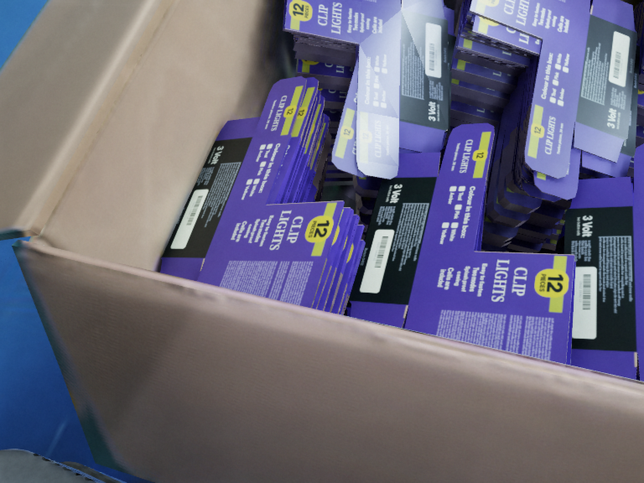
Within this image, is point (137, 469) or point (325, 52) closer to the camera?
point (137, 469)

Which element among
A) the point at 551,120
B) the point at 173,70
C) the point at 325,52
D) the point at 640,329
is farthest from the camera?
the point at 325,52

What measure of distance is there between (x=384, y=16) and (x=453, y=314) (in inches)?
10.32

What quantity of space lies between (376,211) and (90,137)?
202 mm

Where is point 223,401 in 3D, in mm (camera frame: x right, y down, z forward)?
(-52, 84, 323)

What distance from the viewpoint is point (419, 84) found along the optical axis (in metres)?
0.488

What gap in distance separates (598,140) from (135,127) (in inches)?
12.49

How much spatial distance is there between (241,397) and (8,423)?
0.814 metres

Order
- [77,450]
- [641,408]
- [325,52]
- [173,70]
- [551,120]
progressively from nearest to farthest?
[641,408] < [173,70] < [551,120] < [325,52] < [77,450]

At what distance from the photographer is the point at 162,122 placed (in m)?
0.393

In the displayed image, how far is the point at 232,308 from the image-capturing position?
0.903 ft

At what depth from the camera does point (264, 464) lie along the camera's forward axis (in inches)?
13.70

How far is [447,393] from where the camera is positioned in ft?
0.871

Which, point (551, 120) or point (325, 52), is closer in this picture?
point (551, 120)

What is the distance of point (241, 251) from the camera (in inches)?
15.68

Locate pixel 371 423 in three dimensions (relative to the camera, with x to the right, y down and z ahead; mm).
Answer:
(24, 88, 295)

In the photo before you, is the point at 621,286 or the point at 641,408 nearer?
the point at 641,408

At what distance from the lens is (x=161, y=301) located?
0.288m

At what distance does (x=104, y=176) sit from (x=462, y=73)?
12.64 inches

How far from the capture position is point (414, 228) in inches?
16.47

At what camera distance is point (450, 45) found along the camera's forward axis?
509mm

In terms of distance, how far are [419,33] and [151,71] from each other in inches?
9.32

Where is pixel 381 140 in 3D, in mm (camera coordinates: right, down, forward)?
(45, -76, 460)
